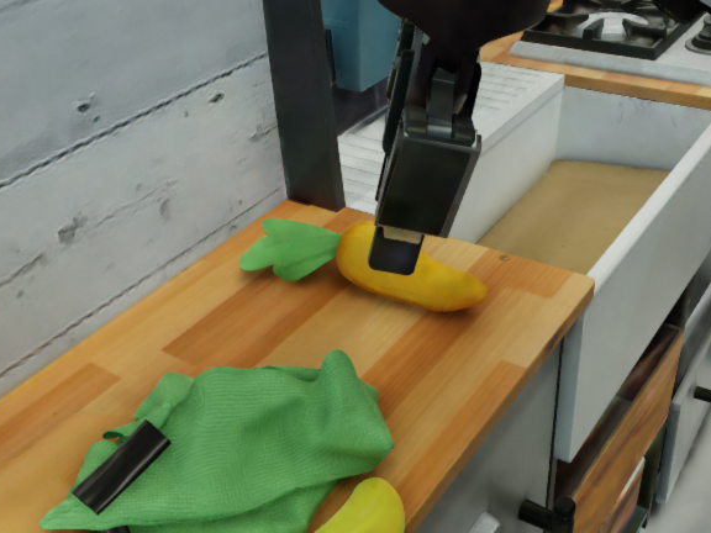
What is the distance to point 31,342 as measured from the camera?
0.513 m

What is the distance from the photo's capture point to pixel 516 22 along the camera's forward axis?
1.087ft

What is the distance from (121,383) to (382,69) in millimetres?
373

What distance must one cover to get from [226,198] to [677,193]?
0.351 metres

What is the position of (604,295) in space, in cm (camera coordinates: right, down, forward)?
(16.8, 2.0, 60.3)

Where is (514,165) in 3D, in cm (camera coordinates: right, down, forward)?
(14.9, -9.5, 83.3)

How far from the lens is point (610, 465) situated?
81.1 cm

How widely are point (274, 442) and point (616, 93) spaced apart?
0.570m

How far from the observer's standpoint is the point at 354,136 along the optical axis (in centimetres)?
78.0

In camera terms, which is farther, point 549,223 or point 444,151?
point 549,223

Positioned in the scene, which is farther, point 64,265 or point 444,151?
point 64,265

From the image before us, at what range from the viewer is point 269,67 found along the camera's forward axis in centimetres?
63.0

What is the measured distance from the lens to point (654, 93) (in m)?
0.830

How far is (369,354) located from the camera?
0.519m

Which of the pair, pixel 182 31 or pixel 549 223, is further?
pixel 549 223

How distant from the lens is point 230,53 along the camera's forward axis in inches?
23.36

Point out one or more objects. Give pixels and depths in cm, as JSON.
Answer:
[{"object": "oven drawer", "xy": [681, 411], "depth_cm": 102.1}, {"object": "stove knob", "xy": [710, 36], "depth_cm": 85.6}, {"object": "toy carrot", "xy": [307, 247], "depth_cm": 57.8}, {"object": "green towel", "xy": [224, 475], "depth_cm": 41.4}]

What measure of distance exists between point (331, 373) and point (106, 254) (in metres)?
0.201
